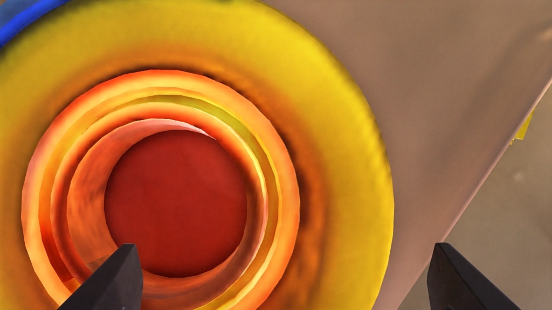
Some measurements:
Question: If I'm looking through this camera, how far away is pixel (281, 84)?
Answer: Approximately 15.2 centimeters.

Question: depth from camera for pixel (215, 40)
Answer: Approximately 15.3 centimeters.

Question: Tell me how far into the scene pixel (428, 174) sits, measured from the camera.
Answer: Approximately 20.4 centimeters.

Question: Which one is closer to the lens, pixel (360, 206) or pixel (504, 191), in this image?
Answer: Pixel (360, 206).

